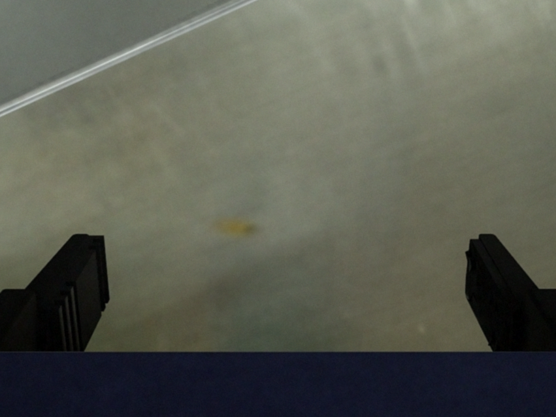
| real distance the spot at 118,347 to the spot at 329,300 (inches) | 3.3 |
| distant one of the spot at 387,27, the spot at 270,333 | spot at 270,333 |
| Distance (the spot at 387,27, the spot at 70,346) (inches) | 6.2 |
| viewer distance to the spot at 118,347 (inches) | 12.0 |
| depth at the spot at 266,393 (inches) | 3.5 |
| depth difference (the spot at 329,300 farther than the spot at 70,346) (inches) | 5.7 |
| lens-to-spot at 304,283 distance (inches) | 11.5 |
